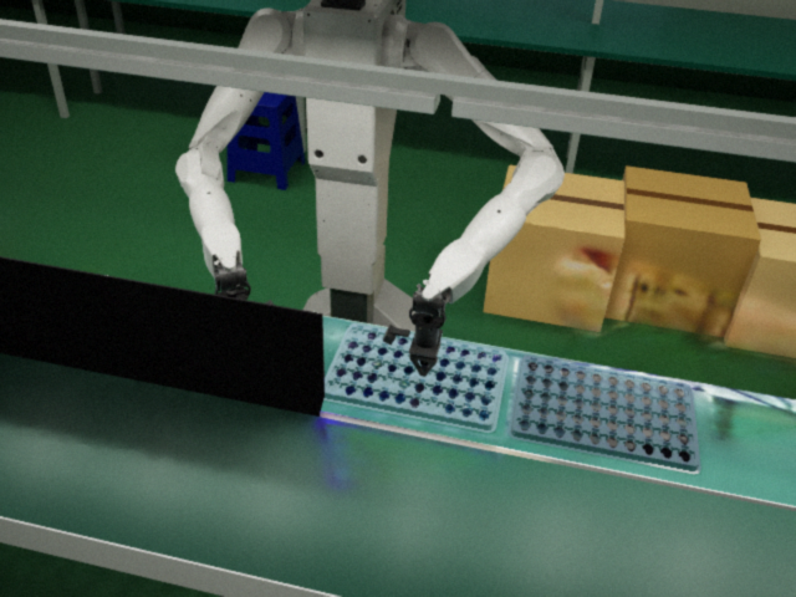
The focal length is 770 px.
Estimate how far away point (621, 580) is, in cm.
149.1
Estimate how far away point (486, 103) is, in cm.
148.9
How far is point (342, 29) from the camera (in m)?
1.860
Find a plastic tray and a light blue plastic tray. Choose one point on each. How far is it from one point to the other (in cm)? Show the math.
Plastic tray: at (669, 424), depth ≈ 182.6 cm
Light blue plastic tray: at (338, 386), depth ≈ 191.0 cm
Difference across the image ≈ 79.3 cm
Depth difference = 191.0 - 182.6 = 8.4 cm
Straight-line distance = sqrt(difference across the image^2 + depth difference^2) = sqrt(79.3^2 + 8.4^2) = 79.7 cm
